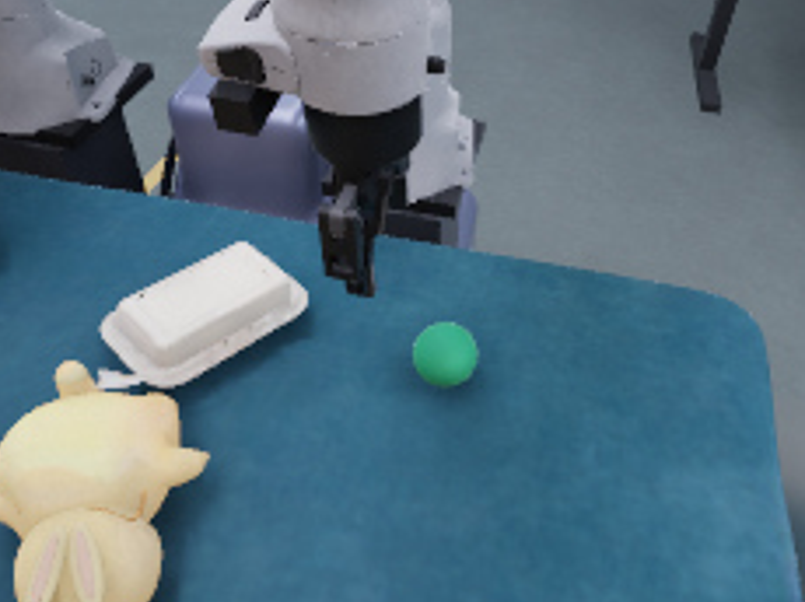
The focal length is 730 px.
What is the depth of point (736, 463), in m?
0.678
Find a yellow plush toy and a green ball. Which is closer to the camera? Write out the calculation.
Yellow plush toy: at (85, 586), depth: about 46.8 cm
Green ball: at (446, 341), depth: about 67.7 cm
Compare the depths: 46.8 < 67.7
Answer: yellow plush toy
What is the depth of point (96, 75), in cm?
99.3
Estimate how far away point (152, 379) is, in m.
0.657
